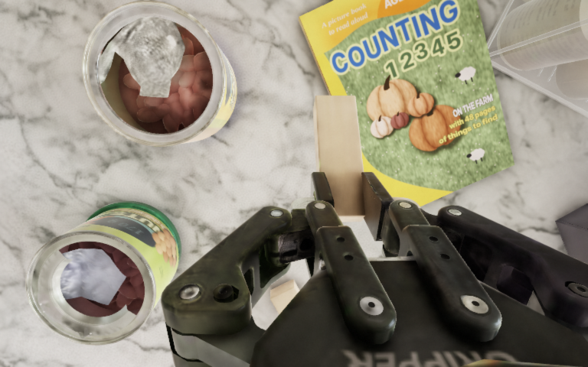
the spot at (x=238, y=303) distance from lens: 0.08m
the spot at (x=557, y=313) vs the spot at (x=164, y=229) nearer: the spot at (x=557, y=313)
the wooden block seen at (x=329, y=158) z-depth: 0.17m
viewer distance to the green lid seen at (x=172, y=229): 0.26m
the spot at (x=296, y=183) depth estimate: 0.27m
sensor-to-spot at (x=204, y=183) distance: 0.27m
depth of the spot at (x=1, y=284): 0.27m
the spot at (x=486, y=158) depth: 0.27m
